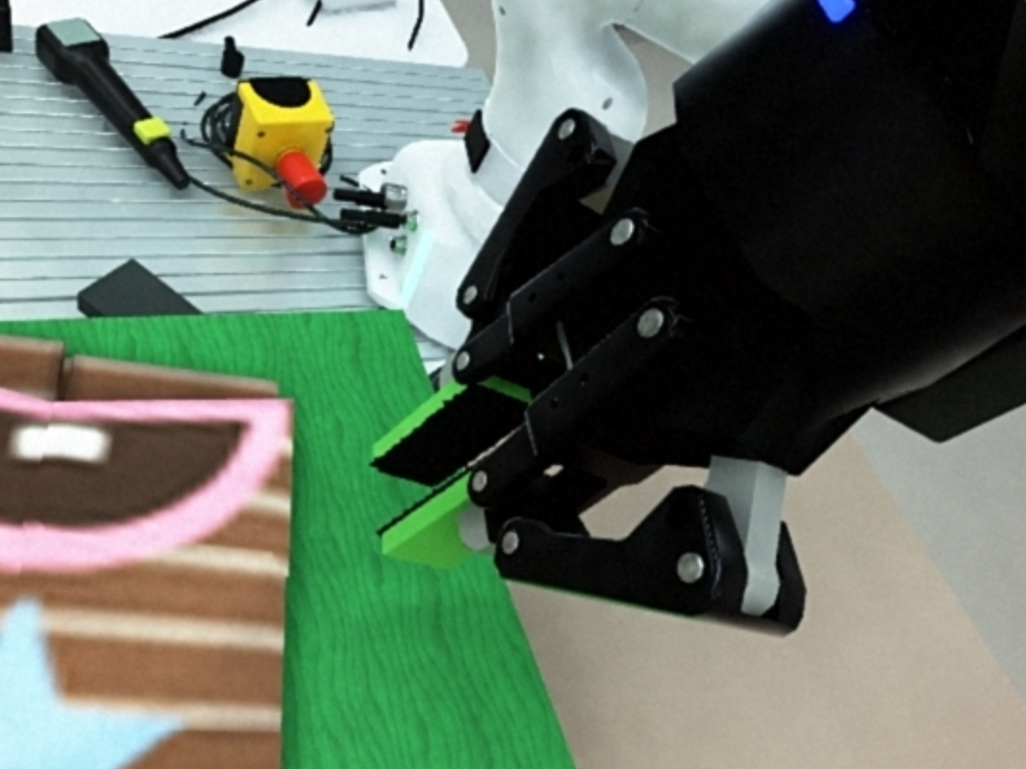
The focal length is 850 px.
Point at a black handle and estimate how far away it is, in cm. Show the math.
Pixel: (75, 49)
Opposite edges: (44, 23), (178, 157)
Size in the image = √((178 - 44)² + (157 - 23)²) = 190 px
True size ≈ 16.4 cm
Depth = focal length × true size / size in the image = 850 × 16.4 / 190 = 73.4 cm
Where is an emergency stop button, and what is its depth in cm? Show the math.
Pixel: (294, 137)
Opposite edges: (227, 132), (326, 143)
Size in the image = √((326 - 227)² + (143 - 132)²) = 100 px
True size ≈ 8.8 cm
Depth = focal length × true size / size in the image = 850 × 8.8 / 100 = 74.8 cm
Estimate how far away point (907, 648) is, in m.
0.54
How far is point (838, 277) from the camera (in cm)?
13.0
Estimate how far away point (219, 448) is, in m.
0.31
